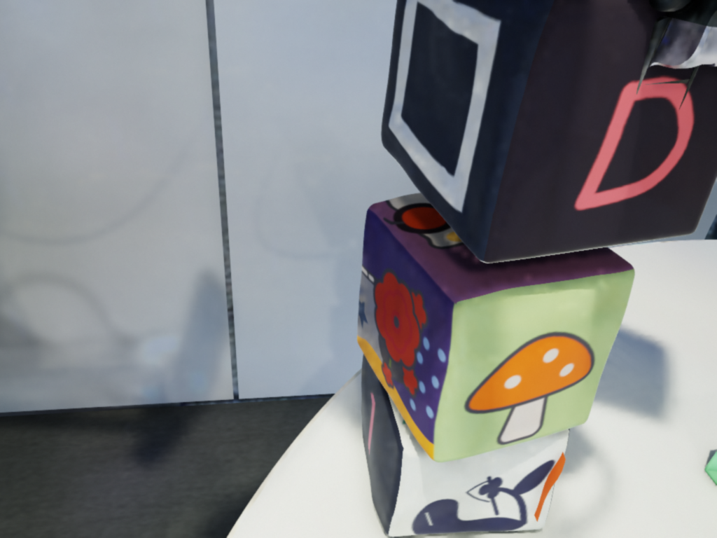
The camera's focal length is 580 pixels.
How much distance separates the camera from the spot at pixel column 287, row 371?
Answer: Approx. 126.4 centimeters.
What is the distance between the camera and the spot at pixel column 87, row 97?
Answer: Approx. 87.3 centimeters.
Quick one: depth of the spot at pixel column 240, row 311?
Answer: Approx. 115.0 centimeters.
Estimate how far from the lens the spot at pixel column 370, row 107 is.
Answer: Approx. 94.6 centimeters.
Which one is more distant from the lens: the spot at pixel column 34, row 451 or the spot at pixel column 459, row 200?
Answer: The spot at pixel column 34, row 451.
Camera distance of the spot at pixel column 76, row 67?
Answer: Approx. 84.7 centimeters.
